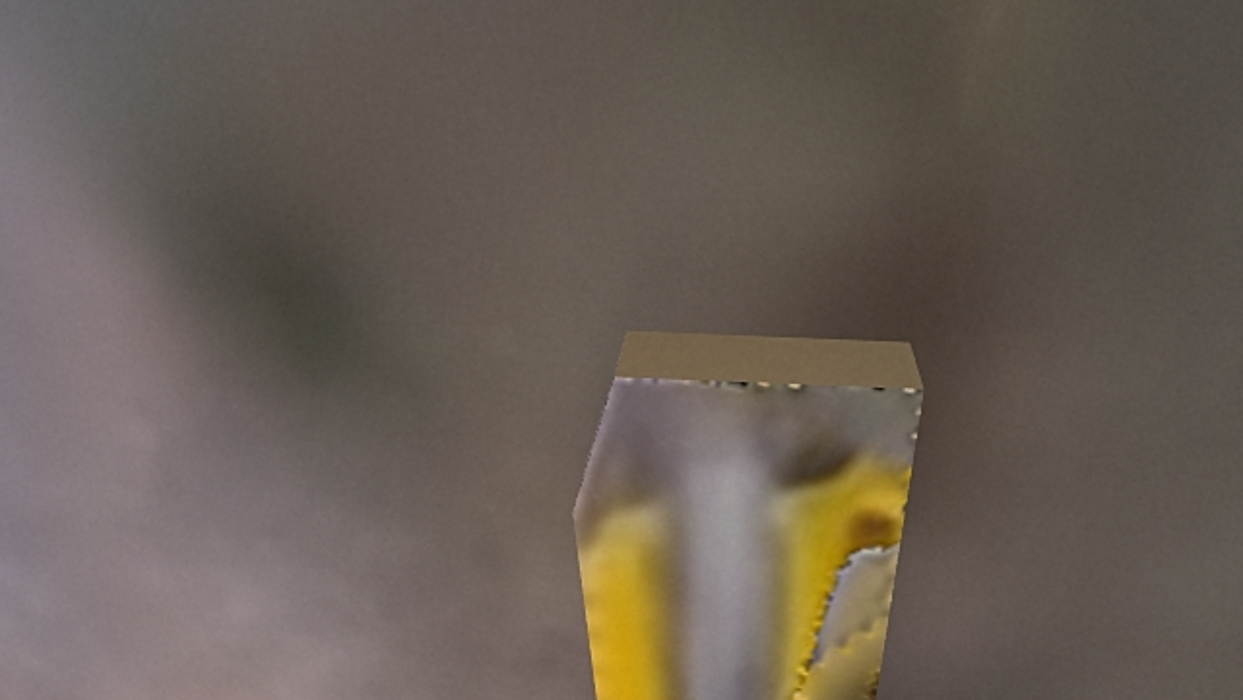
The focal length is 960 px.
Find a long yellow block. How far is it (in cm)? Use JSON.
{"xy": [778, 681], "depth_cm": 12.1}
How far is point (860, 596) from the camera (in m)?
0.114
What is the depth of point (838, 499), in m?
0.107
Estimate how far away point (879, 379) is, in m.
0.101
